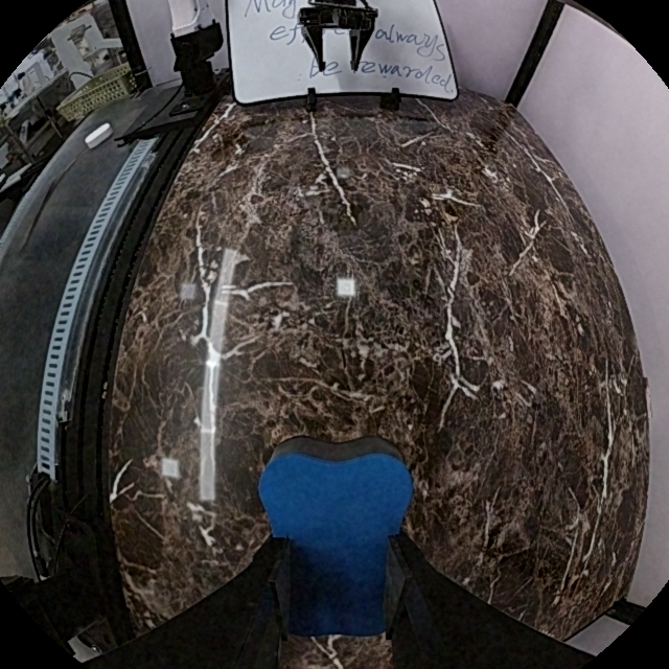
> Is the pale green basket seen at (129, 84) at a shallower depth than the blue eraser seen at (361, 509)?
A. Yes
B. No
B
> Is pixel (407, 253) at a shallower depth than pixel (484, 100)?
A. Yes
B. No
A
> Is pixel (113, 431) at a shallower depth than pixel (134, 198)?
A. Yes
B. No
A
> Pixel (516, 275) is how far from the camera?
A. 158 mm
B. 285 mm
B
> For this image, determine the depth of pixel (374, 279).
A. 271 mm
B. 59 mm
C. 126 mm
A
